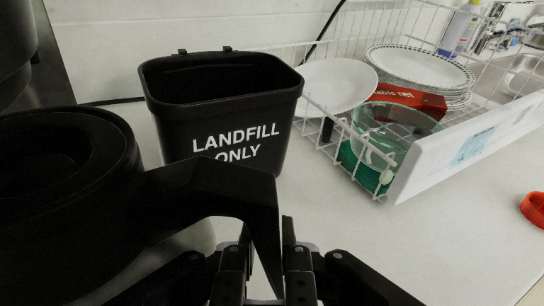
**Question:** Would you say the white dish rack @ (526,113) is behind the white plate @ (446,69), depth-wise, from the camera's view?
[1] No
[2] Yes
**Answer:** 1

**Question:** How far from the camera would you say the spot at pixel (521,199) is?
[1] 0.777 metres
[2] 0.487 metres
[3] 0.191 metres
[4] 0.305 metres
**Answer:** 2

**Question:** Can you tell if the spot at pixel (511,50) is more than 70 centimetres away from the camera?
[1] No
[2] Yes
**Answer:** 2

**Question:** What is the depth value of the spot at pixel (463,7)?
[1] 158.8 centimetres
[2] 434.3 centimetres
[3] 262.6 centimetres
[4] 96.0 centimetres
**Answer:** 4

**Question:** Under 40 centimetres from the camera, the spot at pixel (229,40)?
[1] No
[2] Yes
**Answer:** 1

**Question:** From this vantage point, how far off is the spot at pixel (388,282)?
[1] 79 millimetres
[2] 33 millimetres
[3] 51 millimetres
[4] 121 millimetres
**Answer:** 4

